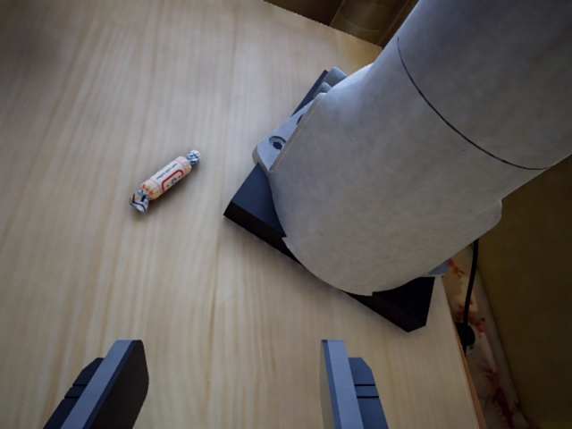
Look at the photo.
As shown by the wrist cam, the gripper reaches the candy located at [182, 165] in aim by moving up.
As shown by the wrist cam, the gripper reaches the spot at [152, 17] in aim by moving up.
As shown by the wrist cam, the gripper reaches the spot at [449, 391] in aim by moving down.
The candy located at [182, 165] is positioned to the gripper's left.
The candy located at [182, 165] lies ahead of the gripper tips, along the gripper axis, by 0.182 m.
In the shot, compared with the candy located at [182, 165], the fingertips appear lower.
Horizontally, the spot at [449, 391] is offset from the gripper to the right.
